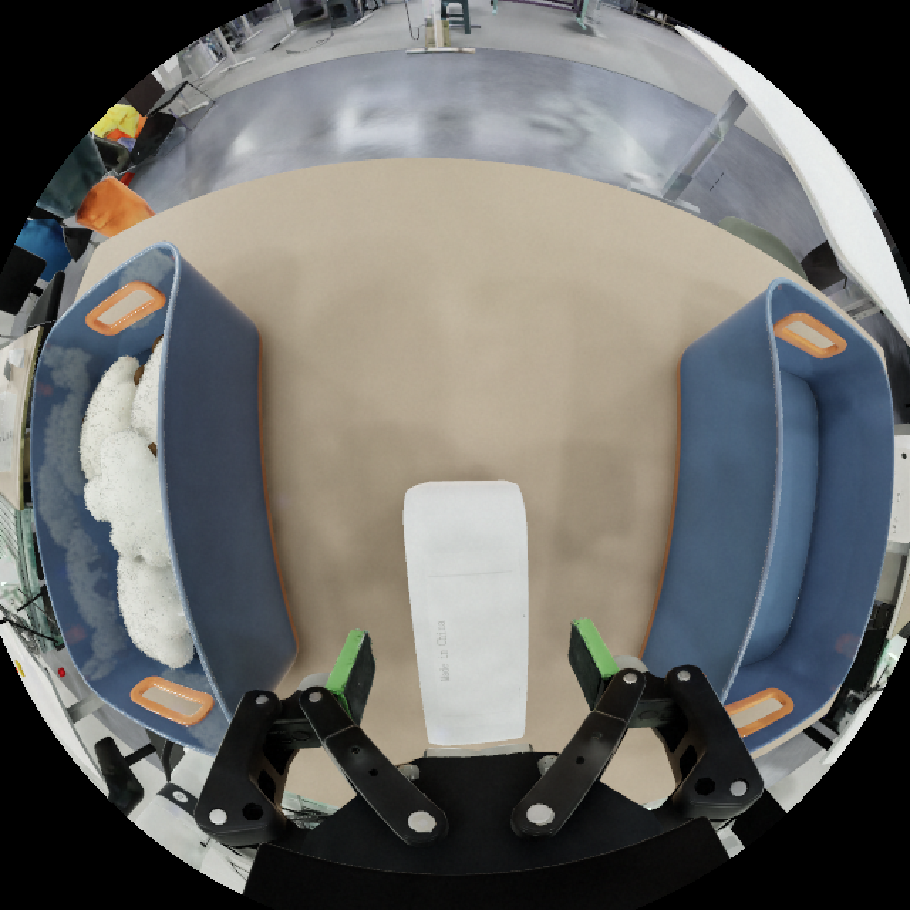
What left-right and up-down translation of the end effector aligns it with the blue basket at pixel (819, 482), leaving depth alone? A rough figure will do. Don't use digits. right: thirty-two centimetres, up: five centimetres
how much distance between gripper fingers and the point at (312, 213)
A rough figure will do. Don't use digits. thirty centimetres
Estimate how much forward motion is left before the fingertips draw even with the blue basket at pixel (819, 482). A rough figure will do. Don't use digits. four centimetres
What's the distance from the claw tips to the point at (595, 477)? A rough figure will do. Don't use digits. eleven centimetres
